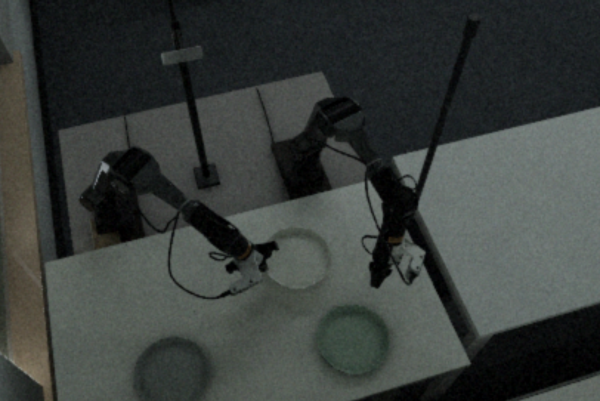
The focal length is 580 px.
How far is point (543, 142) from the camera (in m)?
1.786
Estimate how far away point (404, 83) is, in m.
2.939
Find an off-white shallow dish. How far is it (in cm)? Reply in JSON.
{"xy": [296, 250], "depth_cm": 155.9}
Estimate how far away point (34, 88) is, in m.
2.823
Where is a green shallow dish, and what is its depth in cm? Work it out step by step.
Pixel: (356, 330)
Edges: (316, 339), (389, 339)
Span in pixels = 389 - 316 = 73 px
Actual span ≈ 18.6 cm
Distance = focal length × actual span / span in pixels = 580 × 18.6 / 73 = 147.8 cm
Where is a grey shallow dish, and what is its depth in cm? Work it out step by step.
Pixel: (167, 388)
Edges: (144, 400), (199, 345)
Span in pixels = √((199 - 144)² + (400 - 345)²) = 78 px
Actual span ≈ 18.4 cm
Distance = focal length × actual span / span in pixels = 580 × 18.4 / 78 = 136.8 cm
